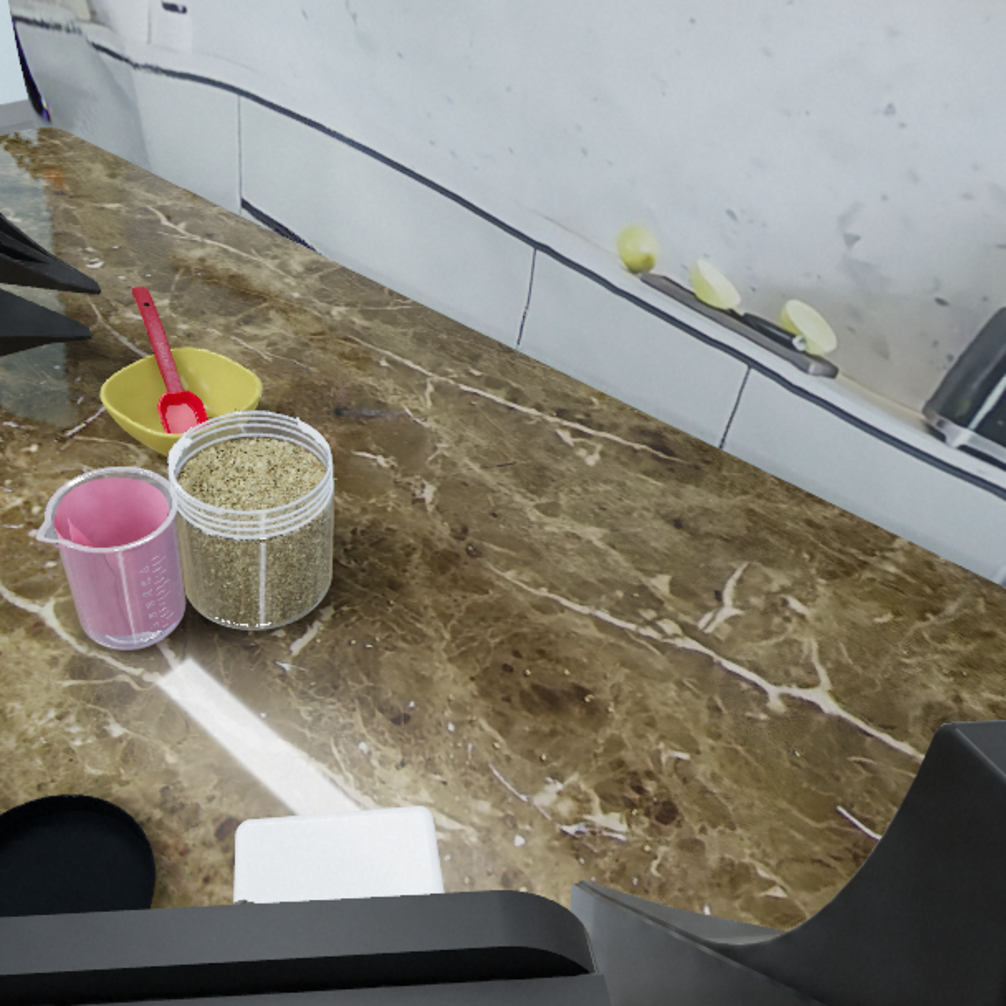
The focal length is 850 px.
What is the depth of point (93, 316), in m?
0.700
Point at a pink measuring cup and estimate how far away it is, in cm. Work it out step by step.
Pixel: (121, 594)
Edge pixels: (103, 468), (117, 650)
Size in the image = sqrt((117 - 103)^2 + (650 - 468)^2) = 183 px
Actual size: about 9.4 cm
Distance = focal length * actual size / size in the image = 850 * 9.4 / 183 = 43.7 cm
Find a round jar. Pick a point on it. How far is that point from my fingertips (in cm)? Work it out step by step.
Where the fingertips would meet: pixel (414, 911), depth: about 15.1 cm
Round jar: pixel (250, 462), depth: about 46.9 cm
Ahead = object depth - fingertip depth = 46.9 - 15.1 = 31.8 cm
Right of the fingertips: about -9.0 cm
Down from the fingertips: about -8.9 cm
Straight-line distance = sqrt(ahead^2 + right^2 + down^2) = sqrt(31.8^2 + (-9.0)^2 + (-8.9)^2) = 34.2 cm
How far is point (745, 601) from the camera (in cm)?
51.5
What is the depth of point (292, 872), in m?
0.235
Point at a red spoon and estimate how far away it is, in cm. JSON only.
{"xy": [187, 414], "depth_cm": 58.4}
